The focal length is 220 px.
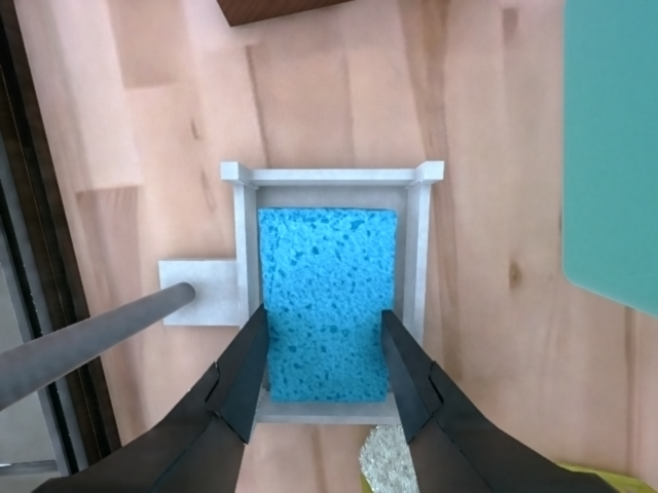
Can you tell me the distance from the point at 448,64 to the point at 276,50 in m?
0.10

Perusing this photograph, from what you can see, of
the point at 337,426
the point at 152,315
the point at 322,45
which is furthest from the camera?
the point at 337,426

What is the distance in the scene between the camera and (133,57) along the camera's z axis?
126mm

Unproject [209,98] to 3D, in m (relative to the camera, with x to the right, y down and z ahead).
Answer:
(-0.070, -0.087, 0.128)

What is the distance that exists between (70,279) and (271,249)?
0.14m

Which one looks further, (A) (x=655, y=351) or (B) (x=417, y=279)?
(A) (x=655, y=351)

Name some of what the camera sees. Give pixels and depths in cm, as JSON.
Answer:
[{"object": "blue sponge", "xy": [303, 295], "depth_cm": 10.5}]

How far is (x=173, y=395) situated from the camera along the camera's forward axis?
0.15 metres

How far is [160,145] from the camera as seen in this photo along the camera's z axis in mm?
131

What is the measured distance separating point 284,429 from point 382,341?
0.355 feet

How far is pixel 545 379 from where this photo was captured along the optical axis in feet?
0.47

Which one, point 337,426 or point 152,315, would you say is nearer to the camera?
point 152,315

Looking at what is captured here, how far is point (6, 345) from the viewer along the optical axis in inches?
41.30

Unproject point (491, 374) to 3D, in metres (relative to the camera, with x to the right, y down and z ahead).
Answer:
(0.107, 0.084, 0.144)

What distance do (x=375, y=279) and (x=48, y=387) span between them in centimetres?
19.9

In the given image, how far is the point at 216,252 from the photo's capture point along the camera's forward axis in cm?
13.8

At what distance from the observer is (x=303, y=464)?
0.503 ft

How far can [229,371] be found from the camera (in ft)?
0.26
